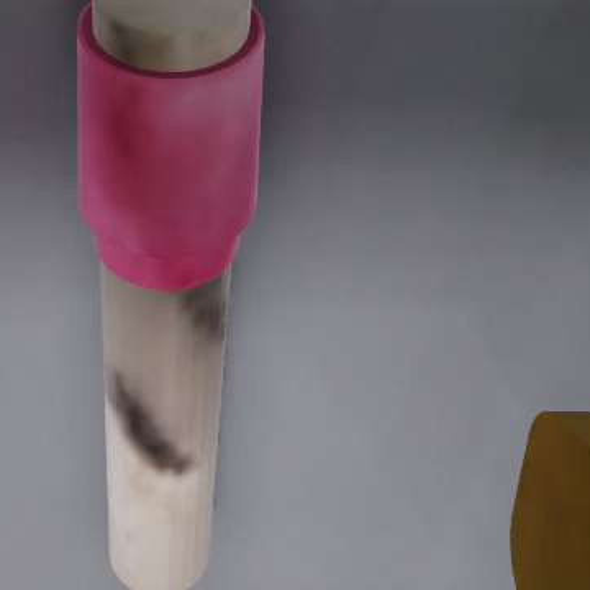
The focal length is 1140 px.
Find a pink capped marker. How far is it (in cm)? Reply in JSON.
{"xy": [177, 331], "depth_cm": 12.4}
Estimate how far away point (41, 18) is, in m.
0.111
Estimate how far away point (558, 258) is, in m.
0.136
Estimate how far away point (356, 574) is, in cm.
19.0
